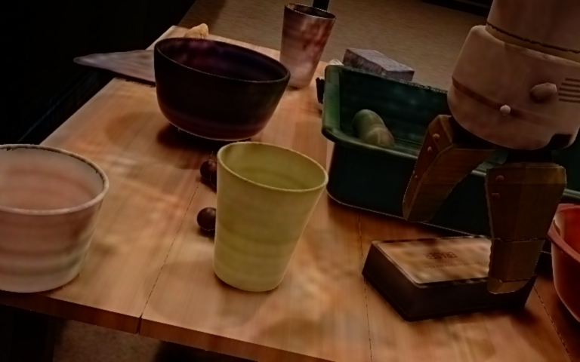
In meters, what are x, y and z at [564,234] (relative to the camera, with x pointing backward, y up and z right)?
(-0.585, -0.046, 0.233)

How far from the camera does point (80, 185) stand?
0.469m

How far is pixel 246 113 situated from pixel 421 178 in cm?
20.3

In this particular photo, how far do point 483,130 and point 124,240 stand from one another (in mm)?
265

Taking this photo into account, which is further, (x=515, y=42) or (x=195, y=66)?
(x=195, y=66)

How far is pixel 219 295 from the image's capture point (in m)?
0.468

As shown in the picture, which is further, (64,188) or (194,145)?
(194,145)

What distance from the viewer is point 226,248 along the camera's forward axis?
0.469 m

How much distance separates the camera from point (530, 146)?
1.468ft

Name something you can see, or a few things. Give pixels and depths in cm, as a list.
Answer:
- grey purple cloth [127,63]: 86.2 cm
- dark purple bowl [206,109]: 65.3 cm
- light green cup [250,195]: 43.8 cm
- tall tapered cup [310,23]: 92.7 cm

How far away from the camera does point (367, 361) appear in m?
0.439

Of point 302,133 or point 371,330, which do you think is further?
point 302,133

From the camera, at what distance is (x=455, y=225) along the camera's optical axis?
63.9 cm

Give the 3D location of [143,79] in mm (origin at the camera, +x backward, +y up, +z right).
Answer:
(-830, 122, -176)

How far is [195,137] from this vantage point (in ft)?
2.294

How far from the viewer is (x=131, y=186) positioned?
1.913 feet

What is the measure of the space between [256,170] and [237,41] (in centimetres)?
68.3

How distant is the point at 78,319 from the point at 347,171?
0.283 meters
